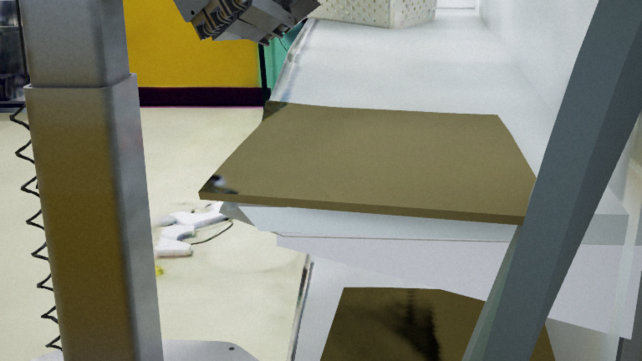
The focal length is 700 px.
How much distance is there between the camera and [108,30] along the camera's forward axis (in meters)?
1.071

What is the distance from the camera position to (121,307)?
3.850ft

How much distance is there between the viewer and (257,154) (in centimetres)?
55.0

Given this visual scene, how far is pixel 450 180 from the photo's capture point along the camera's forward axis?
1.614 ft

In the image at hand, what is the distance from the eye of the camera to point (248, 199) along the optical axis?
0.478 m

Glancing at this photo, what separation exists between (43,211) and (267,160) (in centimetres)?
72.2

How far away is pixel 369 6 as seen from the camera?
113.6 centimetres

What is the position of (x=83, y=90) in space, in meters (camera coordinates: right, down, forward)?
(-0.361, -0.136, 1.057)

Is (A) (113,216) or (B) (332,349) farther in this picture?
(A) (113,216)

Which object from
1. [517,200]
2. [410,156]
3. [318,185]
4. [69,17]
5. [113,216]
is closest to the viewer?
[517,200]

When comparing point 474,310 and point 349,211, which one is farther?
point 474,310

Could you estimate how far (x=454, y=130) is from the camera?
0.600 meters

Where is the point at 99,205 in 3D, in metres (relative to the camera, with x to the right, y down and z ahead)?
(-0.354, 0.039, 1.116)

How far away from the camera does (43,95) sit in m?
1.065

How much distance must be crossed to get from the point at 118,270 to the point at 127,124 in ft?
0.793

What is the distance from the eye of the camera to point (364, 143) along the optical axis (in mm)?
571

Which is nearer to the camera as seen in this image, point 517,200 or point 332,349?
point 517,200

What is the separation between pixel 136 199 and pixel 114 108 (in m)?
0.179

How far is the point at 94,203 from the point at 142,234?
4.97 inches

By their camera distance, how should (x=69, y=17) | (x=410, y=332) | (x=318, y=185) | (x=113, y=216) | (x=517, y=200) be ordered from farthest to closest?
(x=113, y=216) → (x=69, y=17) → (x=410, y=332) → (x=318, y=185) → (x=517, y=200)

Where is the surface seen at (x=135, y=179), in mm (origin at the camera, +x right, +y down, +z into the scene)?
(-313, -2, 1174)

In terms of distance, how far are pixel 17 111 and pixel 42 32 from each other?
16.2 cm
